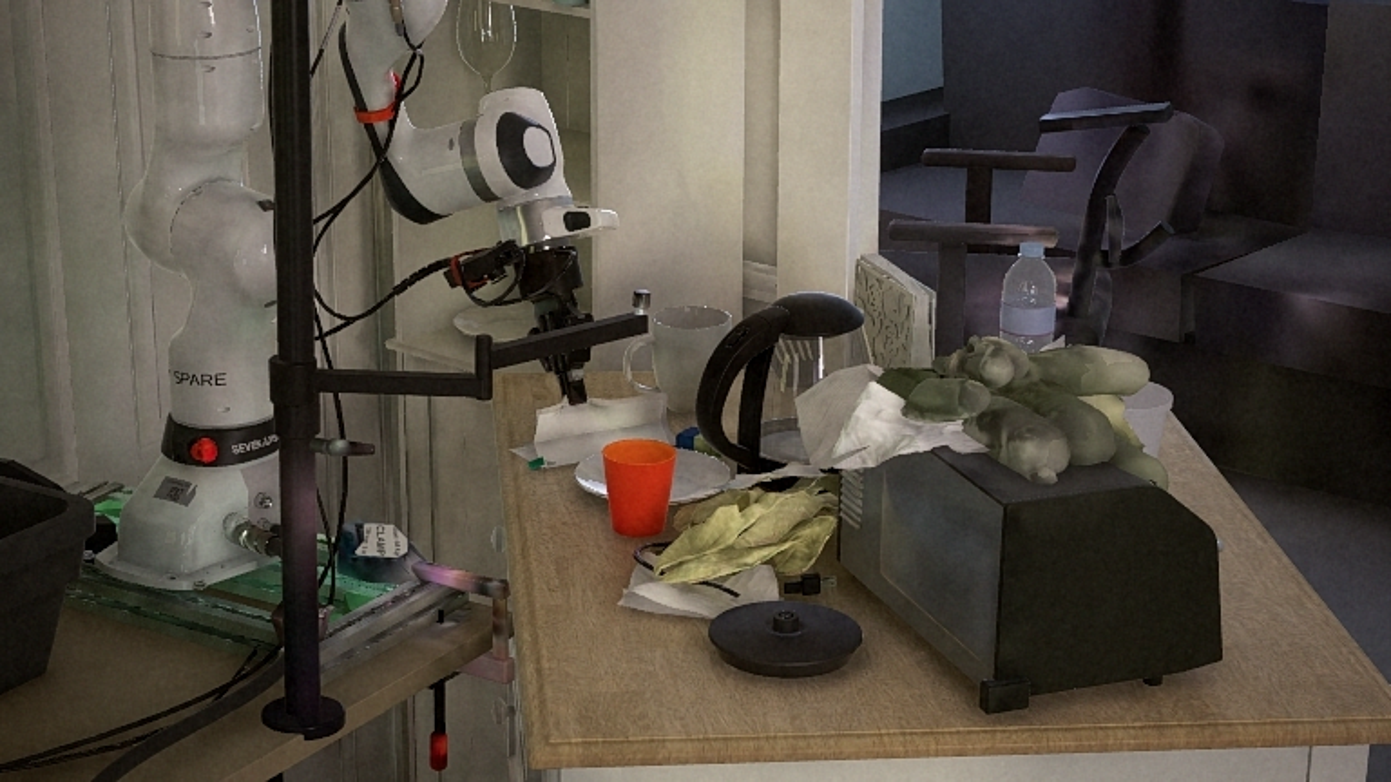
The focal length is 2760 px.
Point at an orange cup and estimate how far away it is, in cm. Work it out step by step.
Location: (640, 493)
Opposite edges: (639, 440), (639, 537)
Size in pixels = 537 - 440 = 97 px
Real size: about 10.8 cm
Distance = focal length * real size / size in pixels = 2760 * 10.8 / 97 = 307.3 cm
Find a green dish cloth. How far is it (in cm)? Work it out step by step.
Location: (779, 520)
Opposite edges: (668, 547), (837, 519)
Size in pixels = sqrt((837 - 668)^2 + (547 - 519)^2) = 171 px
Real size: about 17.1 cm
Distance = focal length * real size / size in pixels = 2760 * 17.1 / 171 = 276.0 cm
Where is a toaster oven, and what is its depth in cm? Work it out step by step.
Location: (988, 534)
Opposite edges: (1027, 707), (1031, 481)
Size in pixels = sqrt((1031 - 1027)^2 + (707 - 481)^2) = 226 px
Real size: about 20.6 cm
Distance = focal length * real size / size in pixels = 2760 * 20.6 / 226 = 251.6 cm
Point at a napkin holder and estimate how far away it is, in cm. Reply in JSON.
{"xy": [920, 341], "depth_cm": 319.0}
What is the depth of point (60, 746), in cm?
251.0
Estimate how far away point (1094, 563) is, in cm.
248.2
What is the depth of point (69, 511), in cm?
265.8
